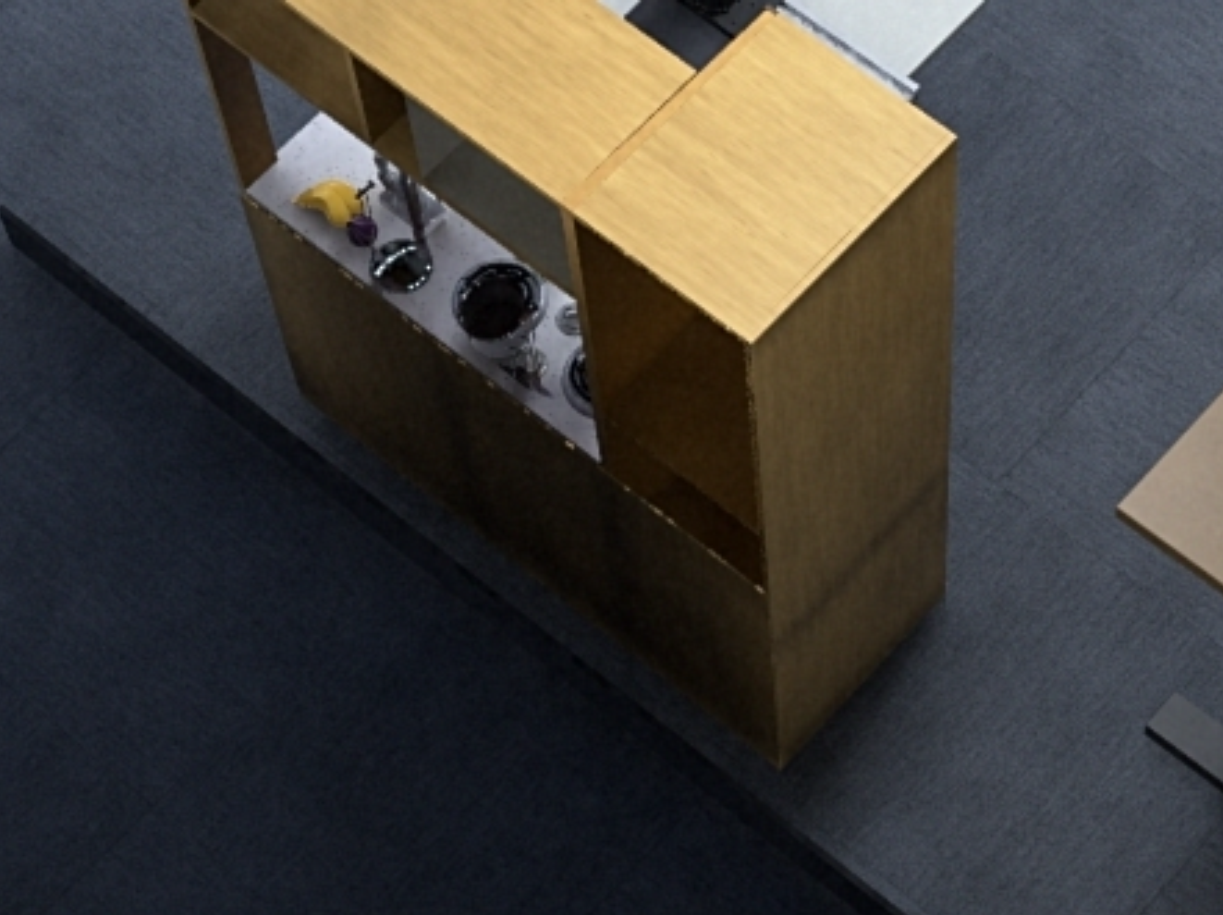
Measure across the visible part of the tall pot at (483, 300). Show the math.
Real size ≈ 10.8 cm
Edges: (493, 277), (493, 357)
Size in the image = 357 − 277 = 80 px
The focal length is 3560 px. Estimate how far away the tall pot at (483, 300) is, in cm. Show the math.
Depth = focal length × real size / size in the image = 3560 × 10.8 / 80 = 480.6 cm
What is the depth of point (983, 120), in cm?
565.1
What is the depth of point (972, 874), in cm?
509.2
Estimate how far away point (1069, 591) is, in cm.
528.5
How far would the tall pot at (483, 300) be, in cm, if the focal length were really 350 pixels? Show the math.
Depth = focal length × real size / size in the image = 350 × 10.8 / 80 = 47.3 cm
